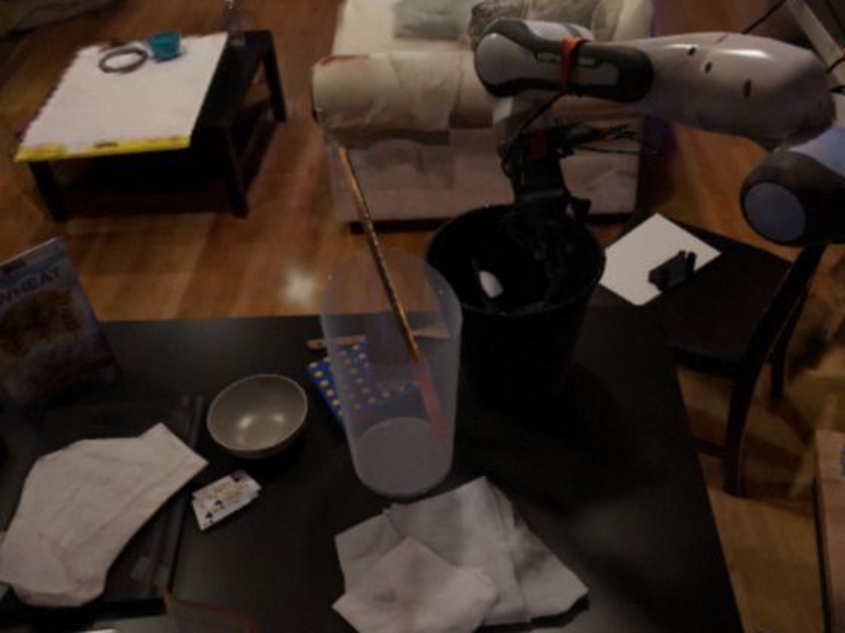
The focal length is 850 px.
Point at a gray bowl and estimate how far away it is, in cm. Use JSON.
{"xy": [250, 422], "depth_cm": 145.6}
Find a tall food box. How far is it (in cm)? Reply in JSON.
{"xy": [71, 360], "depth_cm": 150.6}
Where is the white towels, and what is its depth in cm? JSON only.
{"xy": [457, 537], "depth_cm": 124.7}
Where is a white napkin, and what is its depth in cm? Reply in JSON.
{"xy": [427, 623], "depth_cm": 112.3}
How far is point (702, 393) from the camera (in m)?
2.402
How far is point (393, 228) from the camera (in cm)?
310.2
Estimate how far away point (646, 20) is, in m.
2.614
